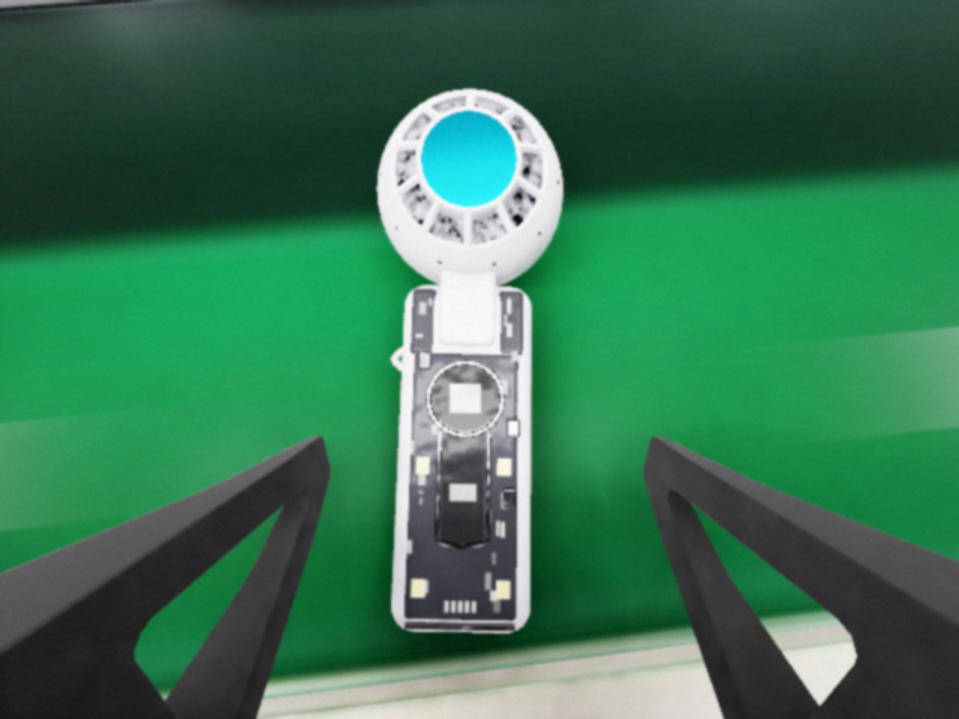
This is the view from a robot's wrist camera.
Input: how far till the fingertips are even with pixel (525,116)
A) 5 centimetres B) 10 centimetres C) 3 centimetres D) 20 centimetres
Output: A
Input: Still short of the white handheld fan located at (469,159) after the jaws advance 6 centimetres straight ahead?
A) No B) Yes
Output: A
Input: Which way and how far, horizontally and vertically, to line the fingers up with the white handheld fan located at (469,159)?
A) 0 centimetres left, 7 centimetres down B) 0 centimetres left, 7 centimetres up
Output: B
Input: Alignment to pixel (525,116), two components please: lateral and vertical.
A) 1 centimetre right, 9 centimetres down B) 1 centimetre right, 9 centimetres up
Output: B
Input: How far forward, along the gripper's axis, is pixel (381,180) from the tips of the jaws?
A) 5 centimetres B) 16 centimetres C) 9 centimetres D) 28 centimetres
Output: A
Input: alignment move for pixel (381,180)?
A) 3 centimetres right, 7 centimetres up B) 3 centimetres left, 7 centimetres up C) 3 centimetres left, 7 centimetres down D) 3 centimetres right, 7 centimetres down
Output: B
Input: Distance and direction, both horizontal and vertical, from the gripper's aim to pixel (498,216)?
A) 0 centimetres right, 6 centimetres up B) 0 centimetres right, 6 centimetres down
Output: A
